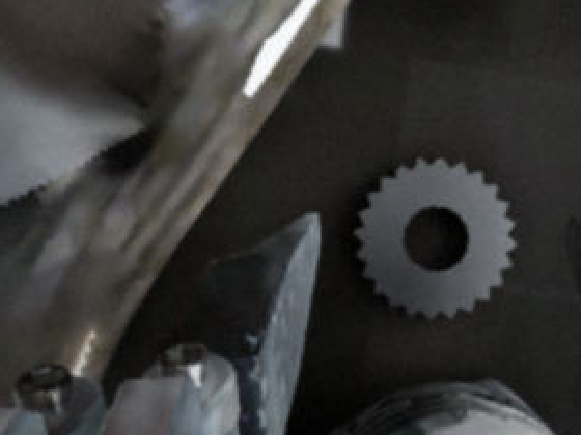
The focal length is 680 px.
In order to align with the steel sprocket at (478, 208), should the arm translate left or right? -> right
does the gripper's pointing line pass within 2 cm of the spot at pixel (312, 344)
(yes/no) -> no
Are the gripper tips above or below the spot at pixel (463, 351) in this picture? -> above
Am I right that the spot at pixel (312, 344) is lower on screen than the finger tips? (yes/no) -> yes
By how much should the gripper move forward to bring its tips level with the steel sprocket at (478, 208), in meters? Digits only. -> 0.029
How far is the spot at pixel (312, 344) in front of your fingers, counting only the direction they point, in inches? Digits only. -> 0.8
